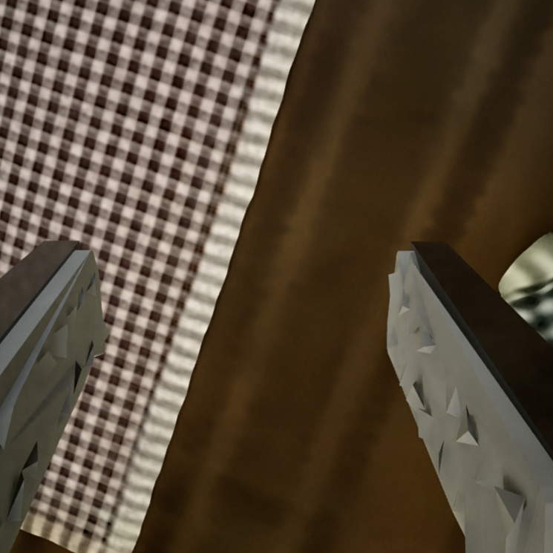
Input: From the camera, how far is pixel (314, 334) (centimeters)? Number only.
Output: 23.1
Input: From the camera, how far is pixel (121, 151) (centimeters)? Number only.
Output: 22.5
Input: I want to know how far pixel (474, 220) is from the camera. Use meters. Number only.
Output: 0.211
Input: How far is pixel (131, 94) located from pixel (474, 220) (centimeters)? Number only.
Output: 14.8
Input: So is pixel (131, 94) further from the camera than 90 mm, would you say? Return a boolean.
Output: True
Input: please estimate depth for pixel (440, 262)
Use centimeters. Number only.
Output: 6.3
